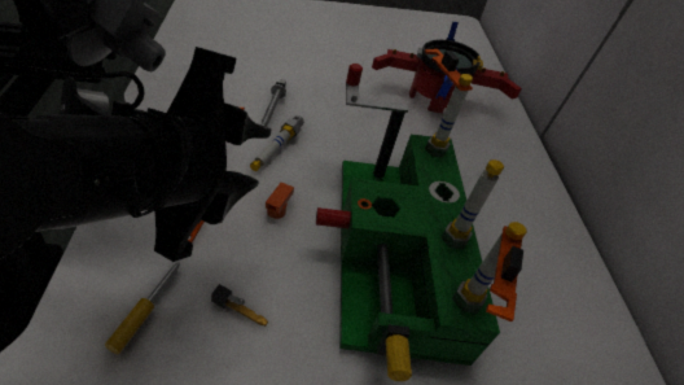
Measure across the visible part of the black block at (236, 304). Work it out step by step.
True size ≈ 5.8 cm
Edges: (213, 291), (268, 323)
Apparent size = √((268 − 213)² + (323 − 291)²) = 64 px
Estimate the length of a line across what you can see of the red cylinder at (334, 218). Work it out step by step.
True size ≈ 3.3 cm
Edges: (316, 216), (349, 220)
Apparent size = √((349 − 316)² + (220 − 216)²) = 33 px
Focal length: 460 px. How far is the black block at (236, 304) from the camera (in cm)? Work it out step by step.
Depth = focal length × true size ÷ apparent size = 460 × 5.8 ÷ 64 = 41.7 cm
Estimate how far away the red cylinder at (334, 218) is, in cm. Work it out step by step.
Depth = focal length × true size ÷ apparent size = 460 × 3.3 ÷ 33 = 46.0 cm
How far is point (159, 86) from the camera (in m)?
0.67
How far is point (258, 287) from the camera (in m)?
0.45
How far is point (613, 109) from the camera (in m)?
0.52
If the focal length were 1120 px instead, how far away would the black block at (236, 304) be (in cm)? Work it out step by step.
Depth = focal length × true size ÷ apparent size = 1120 × 5.8 ÷ 64 = 101.5 cm
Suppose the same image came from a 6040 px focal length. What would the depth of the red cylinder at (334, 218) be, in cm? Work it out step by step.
Depth = focal length × true size ÷ apparent size = 6040 × 3.3 ÷ 33 = 604.0 cm
